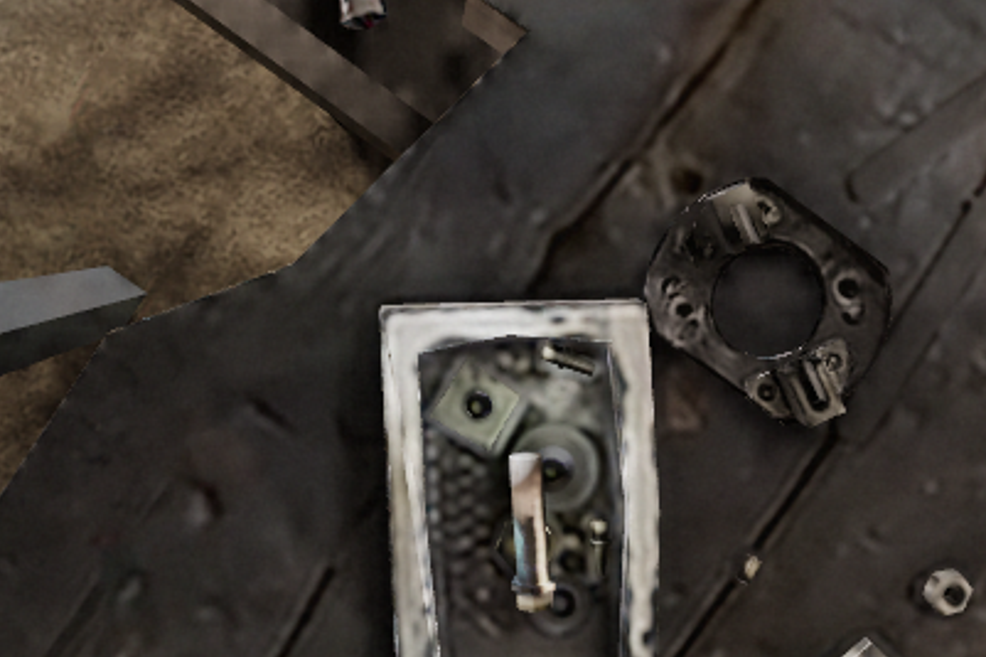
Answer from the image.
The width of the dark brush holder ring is 1.8 inches.
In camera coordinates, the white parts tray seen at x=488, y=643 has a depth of 7.6 inches.
